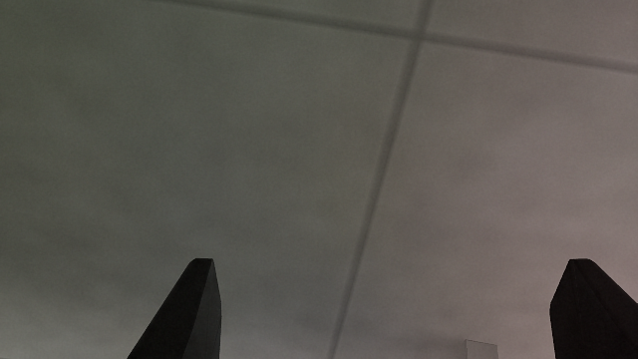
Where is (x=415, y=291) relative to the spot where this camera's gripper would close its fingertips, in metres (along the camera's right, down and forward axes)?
(0.091, 0.104, 0.609)

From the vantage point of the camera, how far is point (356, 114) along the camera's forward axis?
1.790 ft

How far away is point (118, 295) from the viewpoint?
77.0 cm

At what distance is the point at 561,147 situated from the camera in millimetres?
552

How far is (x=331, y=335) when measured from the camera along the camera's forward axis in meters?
0.793

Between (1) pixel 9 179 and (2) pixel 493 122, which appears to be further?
(1) pixel 9 179

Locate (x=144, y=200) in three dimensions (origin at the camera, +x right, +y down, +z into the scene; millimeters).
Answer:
(-168, 21, 646)

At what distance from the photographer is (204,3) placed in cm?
48.3

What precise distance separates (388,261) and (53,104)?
1.144 feet

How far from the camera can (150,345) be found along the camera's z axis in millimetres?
81

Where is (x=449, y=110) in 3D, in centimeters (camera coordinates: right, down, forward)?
(10.4, -5.5, 53.5)

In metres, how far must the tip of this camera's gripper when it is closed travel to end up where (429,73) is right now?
0.422

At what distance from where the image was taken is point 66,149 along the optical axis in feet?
1.981

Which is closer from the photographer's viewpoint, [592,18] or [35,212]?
[592,18]

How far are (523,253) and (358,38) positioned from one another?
0.293 meters

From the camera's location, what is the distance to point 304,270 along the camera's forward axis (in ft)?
2.314

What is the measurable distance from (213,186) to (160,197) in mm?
57

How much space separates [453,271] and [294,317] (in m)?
0.197

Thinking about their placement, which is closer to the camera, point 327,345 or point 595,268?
point 595,268

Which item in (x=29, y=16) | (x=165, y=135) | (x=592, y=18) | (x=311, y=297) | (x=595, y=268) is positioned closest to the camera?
(x=595, y=268)

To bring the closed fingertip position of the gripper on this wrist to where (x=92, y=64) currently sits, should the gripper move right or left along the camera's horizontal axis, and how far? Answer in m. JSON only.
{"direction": "left", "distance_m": 0.190}

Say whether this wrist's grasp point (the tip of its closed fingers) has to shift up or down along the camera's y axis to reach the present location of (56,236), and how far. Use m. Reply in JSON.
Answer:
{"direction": "down", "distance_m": 0.044}

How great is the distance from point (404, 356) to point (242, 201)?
316mm

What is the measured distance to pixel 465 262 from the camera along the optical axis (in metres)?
0.673

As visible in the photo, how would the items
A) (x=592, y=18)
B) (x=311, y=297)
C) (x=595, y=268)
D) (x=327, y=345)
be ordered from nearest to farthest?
(x=595, y=268), (x=592, y=18), (x=311, y=297), (x=327, y=345)

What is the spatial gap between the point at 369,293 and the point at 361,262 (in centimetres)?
5.5

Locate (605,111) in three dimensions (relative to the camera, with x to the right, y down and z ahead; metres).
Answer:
(0.223, -0.053, 0.522)
